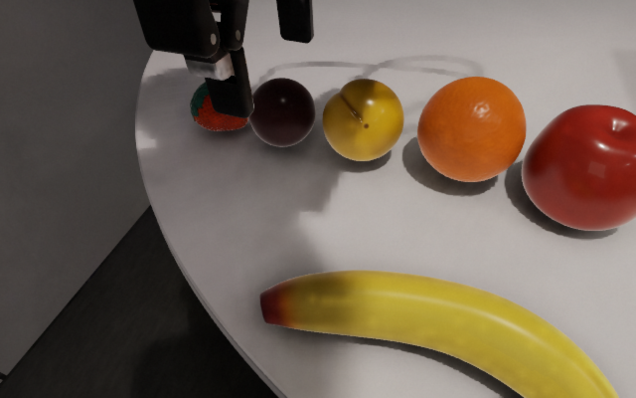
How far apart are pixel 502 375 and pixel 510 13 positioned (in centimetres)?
46.6

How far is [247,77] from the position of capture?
18.7 cm

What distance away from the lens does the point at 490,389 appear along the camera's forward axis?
0.192 metres

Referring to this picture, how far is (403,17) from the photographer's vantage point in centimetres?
48.4

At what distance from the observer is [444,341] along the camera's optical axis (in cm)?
18.5

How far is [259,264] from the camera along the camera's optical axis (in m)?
0.244

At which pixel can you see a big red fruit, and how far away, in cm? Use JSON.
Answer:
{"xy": [586, 165], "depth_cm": 22.1}

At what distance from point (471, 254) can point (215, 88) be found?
182mm

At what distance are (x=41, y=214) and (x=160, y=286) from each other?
342 mm

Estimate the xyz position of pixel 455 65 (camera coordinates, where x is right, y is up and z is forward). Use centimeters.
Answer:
(14.4, 13.9, 40.3)

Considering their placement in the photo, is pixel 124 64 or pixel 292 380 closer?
pixel 292 380

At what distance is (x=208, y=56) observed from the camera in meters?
0.150

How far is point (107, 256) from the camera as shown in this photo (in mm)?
1140

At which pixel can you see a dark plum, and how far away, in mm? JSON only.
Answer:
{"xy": [280, 117], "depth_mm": 285}

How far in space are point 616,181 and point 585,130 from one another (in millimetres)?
33

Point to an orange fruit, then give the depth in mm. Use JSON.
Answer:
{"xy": [493, 136], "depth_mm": 238}

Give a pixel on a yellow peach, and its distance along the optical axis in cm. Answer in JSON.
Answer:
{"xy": [349, 122], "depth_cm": 26.5}

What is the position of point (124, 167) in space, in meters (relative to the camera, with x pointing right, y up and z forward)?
(-0.560, 0.091, 1.119)

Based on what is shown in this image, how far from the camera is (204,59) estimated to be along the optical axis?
16.5 centimetres

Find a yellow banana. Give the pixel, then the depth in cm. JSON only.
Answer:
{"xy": [493, 324], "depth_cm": 17.6}

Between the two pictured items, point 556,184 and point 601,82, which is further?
point 601,82

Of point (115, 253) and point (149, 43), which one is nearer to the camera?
point (149, 43)
